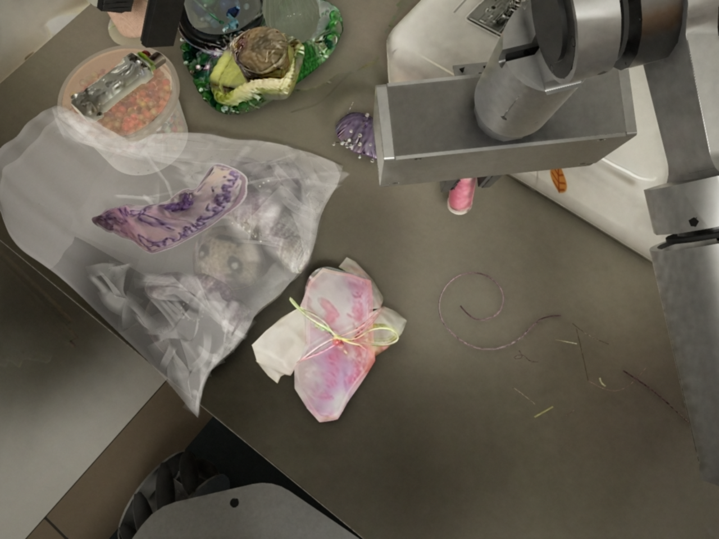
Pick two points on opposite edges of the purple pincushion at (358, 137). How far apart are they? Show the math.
Physical span ~ 3.6 cm
Endpoints: (351, 151), (370, 116)
Span in pixels = sqrt((370 - 351)**2 + (151 - 116)**2) = 40 px
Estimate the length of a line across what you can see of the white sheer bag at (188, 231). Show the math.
Physical span ~ 24.8 cm
Endpoints: (33, 118), (277, 297)
Span in pixels = sqrt((277 - 33)**2 + (297 - 118)**2) = 303 px
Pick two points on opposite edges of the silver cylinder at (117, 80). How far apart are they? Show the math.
Physical span ~ 2.6 cm
Endpoints: (110, 70), (127, 94)
Span in pixels = sqrt((127 - 110)**2 + (94 - 70)**2) = 29 px
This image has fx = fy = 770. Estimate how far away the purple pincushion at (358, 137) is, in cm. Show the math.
Depth = focal length * physical span / span in pixels = 770 * 3.6 / 40 = 69.3 cm
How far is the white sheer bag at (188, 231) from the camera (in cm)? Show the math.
Depth = focal length * physical span / span in pixels = 770 * 24.8 / 303 = 63.0 cm
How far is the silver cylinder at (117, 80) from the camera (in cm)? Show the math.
Depth = focal length * physical span / span in pixels = 770 * 2.6 / 29 = 69.0 cm
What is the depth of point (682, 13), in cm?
27.5
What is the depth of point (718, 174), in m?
0.28
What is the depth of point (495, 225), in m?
0.67
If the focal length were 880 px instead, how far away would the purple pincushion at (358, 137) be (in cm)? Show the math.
Depth = focal length * physical span / span in pixels = 880 * 3.6 / 40 = 79.2 cm
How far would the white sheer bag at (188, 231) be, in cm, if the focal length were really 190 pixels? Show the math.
Depth = focal length * physical span / span in pixels = 190 * 24.8 / 303 = 15.6 cm
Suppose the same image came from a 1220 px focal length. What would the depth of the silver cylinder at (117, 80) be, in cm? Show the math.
Depth = focal length * physical span / span in pixels = 1220 * 2.6 / 29 = 109.4 cm
